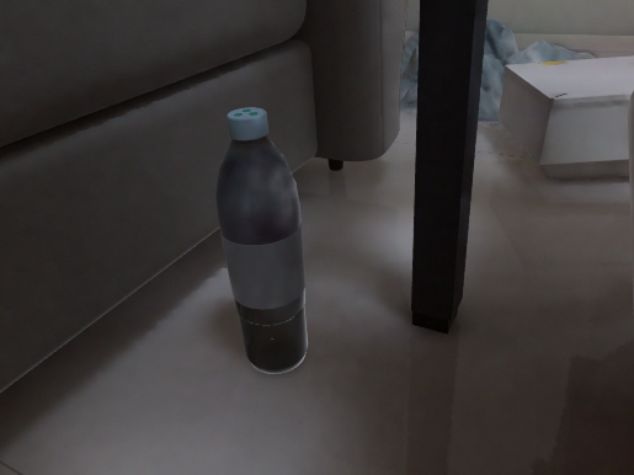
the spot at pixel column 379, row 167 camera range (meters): 0.925
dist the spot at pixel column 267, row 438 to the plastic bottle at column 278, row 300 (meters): 0.115
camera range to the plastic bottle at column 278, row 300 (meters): 0.457
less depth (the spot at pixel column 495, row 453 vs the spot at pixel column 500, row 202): spot at pixel column 495, row 453
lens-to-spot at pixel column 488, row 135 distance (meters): 1.026
